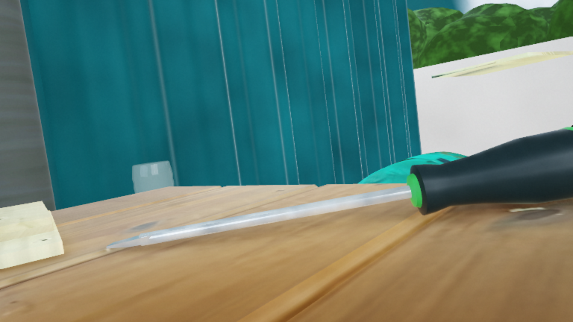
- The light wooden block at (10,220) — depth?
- 22.9 centimetres.
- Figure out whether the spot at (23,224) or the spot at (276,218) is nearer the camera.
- The spot at (276,218).
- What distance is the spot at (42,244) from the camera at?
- 19.2 centimetres.
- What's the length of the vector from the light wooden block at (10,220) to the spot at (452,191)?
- 24.6 centimetres.
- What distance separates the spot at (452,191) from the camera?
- 16.9 centimetres.
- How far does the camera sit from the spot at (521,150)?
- 16.7 centimetres.
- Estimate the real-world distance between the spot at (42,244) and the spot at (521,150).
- 23.0 centimetres.
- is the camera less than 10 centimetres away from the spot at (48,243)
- No.
